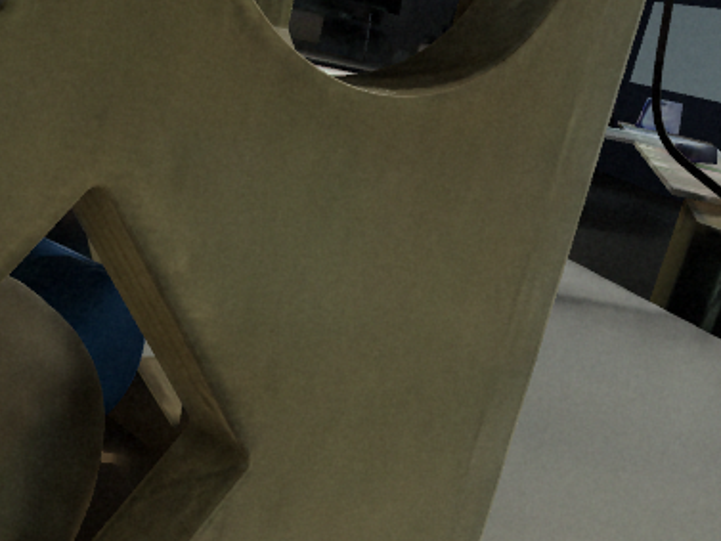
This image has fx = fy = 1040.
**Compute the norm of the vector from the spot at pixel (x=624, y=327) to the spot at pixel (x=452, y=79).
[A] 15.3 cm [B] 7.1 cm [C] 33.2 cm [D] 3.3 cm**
C

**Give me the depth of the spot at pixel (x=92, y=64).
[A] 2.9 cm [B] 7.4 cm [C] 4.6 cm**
B

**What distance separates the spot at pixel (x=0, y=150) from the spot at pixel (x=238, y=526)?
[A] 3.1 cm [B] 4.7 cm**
B

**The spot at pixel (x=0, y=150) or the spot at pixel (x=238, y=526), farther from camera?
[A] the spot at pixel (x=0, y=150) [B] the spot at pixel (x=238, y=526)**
B

